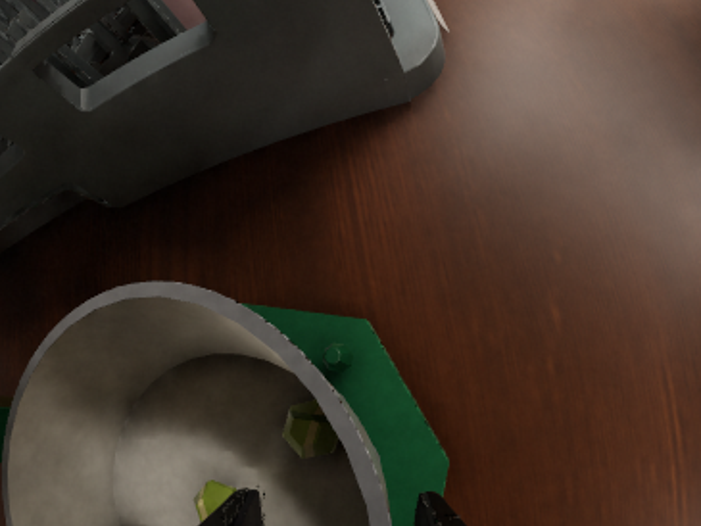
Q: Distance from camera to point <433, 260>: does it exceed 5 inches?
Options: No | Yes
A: Yes
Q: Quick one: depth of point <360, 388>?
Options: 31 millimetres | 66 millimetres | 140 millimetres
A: 140 millimetres
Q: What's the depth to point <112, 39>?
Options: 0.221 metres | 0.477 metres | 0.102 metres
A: 0.221 metres
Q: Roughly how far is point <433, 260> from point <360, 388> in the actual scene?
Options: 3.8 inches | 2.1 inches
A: 2.1 inches
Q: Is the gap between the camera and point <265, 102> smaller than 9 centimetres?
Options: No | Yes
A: No
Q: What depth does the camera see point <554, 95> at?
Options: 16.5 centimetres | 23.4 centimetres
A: 16.5 centimetres
